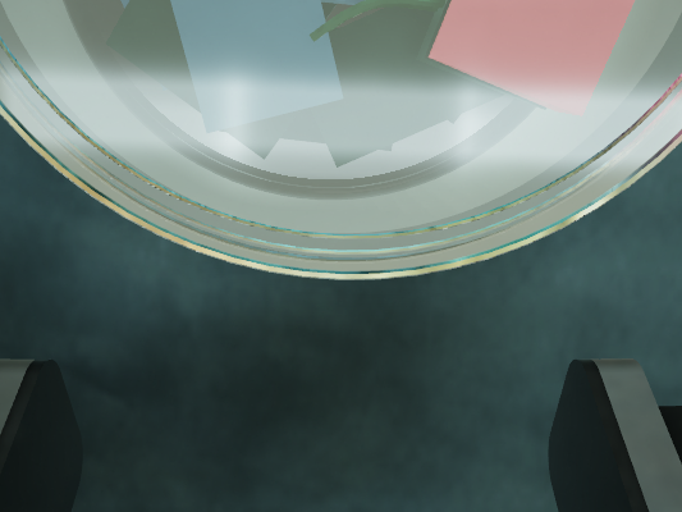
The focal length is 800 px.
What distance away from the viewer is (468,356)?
0.159 meters

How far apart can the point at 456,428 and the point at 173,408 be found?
57 mm

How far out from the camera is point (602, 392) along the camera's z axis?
89 millimetres

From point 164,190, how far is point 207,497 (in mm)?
93

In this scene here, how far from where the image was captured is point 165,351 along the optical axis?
15.8 centimetres

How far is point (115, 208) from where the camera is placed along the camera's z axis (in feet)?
0.303

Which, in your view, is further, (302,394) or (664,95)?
(302,394)

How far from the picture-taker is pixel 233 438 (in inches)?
6.39

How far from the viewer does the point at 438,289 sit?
15.6 centimetres

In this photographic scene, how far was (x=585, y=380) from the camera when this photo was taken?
9.2 cm

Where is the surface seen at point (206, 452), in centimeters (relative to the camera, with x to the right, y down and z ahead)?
(-2.7, 4.0, 16.3)

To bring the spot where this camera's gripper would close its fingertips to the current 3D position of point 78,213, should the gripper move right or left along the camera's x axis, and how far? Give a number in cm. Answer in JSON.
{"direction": "left", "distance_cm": 4.6}

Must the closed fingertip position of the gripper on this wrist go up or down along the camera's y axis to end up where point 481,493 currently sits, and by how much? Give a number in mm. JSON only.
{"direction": "down", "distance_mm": 29}

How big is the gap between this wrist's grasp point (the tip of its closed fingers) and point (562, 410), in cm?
3.1

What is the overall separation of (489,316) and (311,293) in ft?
0.114

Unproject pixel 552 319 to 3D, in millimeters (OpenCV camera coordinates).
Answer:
(41, 12, 157)

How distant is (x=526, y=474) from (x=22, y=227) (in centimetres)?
11.1

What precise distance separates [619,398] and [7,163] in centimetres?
11.6

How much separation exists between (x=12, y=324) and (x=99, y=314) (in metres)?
0.017

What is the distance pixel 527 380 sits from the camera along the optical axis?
6.30 inches

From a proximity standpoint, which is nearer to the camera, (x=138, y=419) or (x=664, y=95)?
(x=664, y=95)

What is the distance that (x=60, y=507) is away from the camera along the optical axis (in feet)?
0.322

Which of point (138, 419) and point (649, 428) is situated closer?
point (649, 428)

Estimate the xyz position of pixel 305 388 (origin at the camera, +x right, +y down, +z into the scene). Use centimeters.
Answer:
(-0.7, 2.6, 16.0)

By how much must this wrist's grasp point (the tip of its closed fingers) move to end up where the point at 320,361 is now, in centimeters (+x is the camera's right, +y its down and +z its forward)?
(-0.1, 0.1, 5.8)
